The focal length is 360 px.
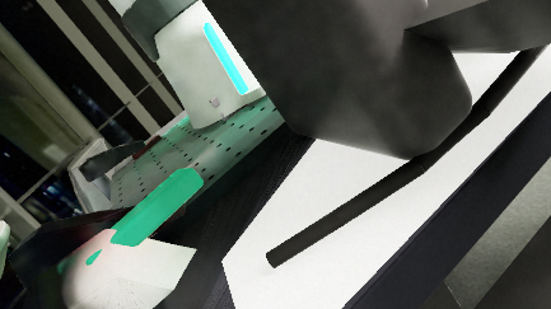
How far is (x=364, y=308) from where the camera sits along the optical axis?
122 millimetres

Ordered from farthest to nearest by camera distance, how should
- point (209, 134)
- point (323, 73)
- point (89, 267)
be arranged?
point (209, 134) > point (89, 267) > point (323, 73)

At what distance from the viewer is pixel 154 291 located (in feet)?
0.611

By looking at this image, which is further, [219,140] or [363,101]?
[219,140]

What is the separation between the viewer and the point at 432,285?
13.4cm

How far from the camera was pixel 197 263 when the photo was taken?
197 millimetres

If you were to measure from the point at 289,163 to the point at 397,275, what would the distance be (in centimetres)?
11.4

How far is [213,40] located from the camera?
1.066 ft

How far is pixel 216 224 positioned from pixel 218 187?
0.101 feet

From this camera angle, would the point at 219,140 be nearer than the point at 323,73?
No

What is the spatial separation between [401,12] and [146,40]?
285mm

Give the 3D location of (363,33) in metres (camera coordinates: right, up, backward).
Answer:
(0.030, 0.043, -0.125)

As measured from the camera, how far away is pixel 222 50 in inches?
12.98

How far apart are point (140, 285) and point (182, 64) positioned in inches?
9.09

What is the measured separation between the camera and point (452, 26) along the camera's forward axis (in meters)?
0.125

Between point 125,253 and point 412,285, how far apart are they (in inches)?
5.41

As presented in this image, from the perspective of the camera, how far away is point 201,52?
0.335 m

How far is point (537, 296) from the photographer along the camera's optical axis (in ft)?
2.925

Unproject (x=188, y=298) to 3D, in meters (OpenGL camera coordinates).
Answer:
(-0.043, -0.069, -0.176)

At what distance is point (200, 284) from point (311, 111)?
0.340ft

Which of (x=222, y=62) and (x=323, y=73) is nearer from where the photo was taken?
(x=323, y=73)

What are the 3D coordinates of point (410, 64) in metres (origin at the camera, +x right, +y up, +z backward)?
(0.049, 0.034, -0.134)

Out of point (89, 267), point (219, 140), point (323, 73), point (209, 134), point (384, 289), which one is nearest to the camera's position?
point (384, 289)
